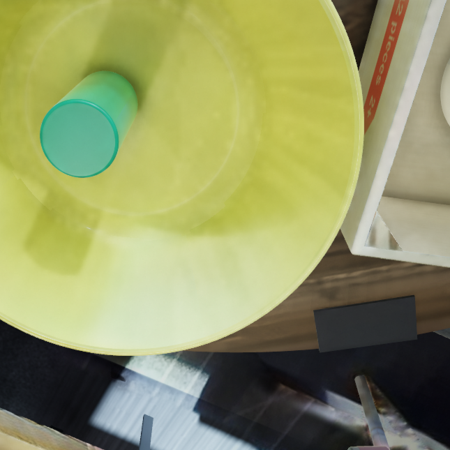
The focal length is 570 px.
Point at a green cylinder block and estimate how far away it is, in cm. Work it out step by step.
Location: (97, 136)
Edge pixels: (54, 105), (124, 140)
Apparent span = √((124 − 54)² + (140 − 105)²) = 78 px
Actual span ≈ 2.8 cm
Distance from the camera = focal length × actual span / apparent span = 570 × 2.8 / 78 = 20.5 cm
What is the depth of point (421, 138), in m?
0.252
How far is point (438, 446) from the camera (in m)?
1.702
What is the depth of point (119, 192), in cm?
27.9
